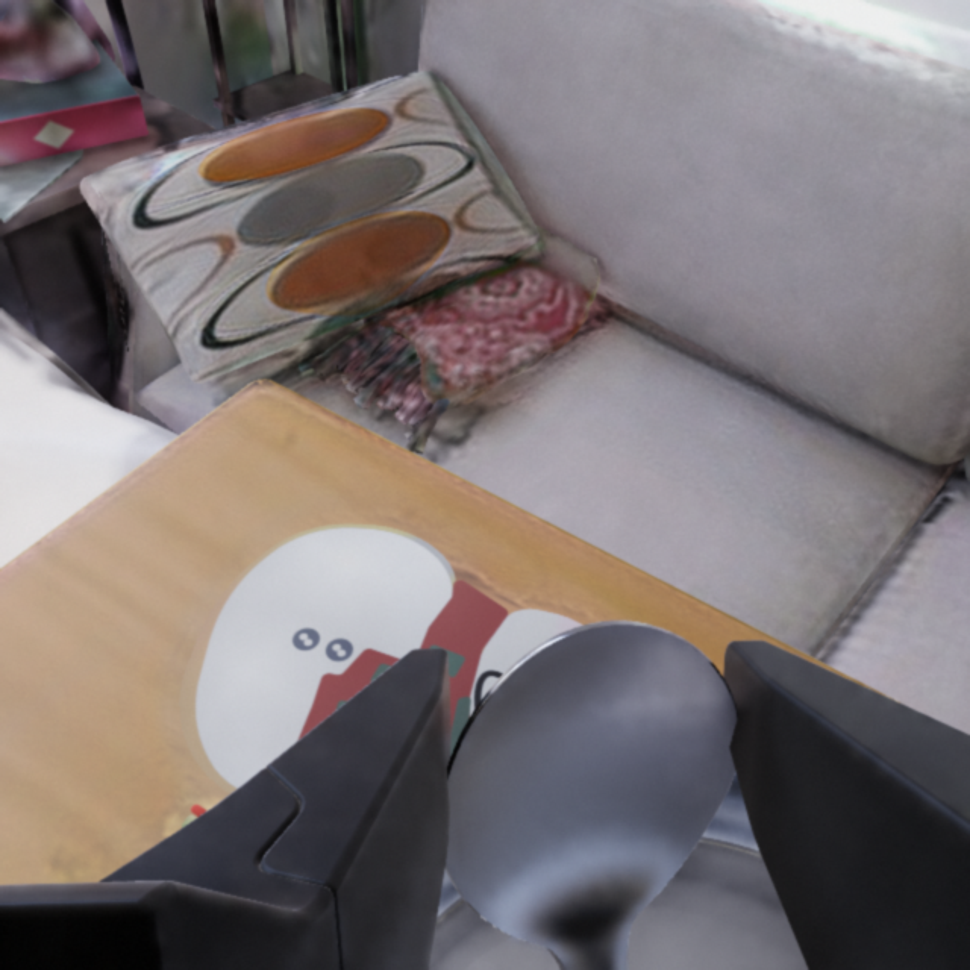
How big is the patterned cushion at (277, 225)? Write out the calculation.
Physical size: about 48.0 cm
Edge pixels: (136, 282), (487, 142)
Apparent size = sqrt((487 - 136)^2 + (282 - 142)^2) = 378 px
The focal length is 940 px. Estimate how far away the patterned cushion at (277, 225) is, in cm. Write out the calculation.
Depth = focal length * physical size / apparent size = 940 * 48.0 / 378 = 119.4 cm
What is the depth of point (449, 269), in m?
1.189
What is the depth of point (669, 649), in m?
0.096
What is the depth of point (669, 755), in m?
0.110
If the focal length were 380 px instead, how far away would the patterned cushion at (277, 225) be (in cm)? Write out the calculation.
Depth = focal length * physical size / apparent size = 380 * 48.0 / 378 = 48.3 cm
